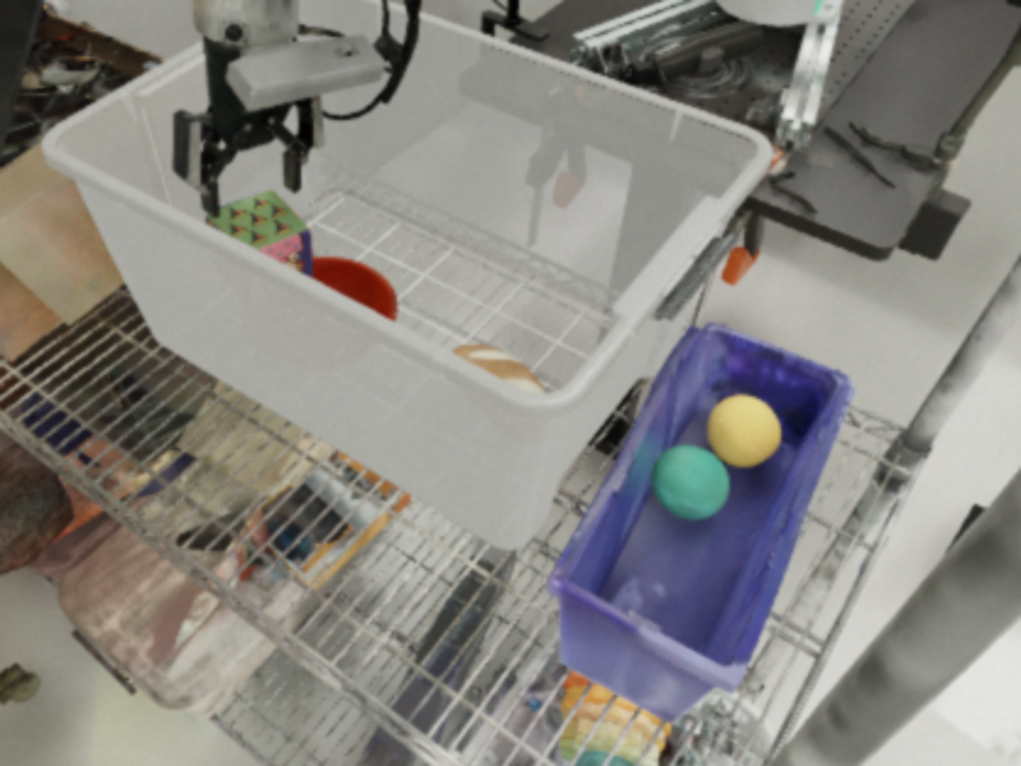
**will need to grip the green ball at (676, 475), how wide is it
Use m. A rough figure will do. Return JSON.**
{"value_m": 0.07}

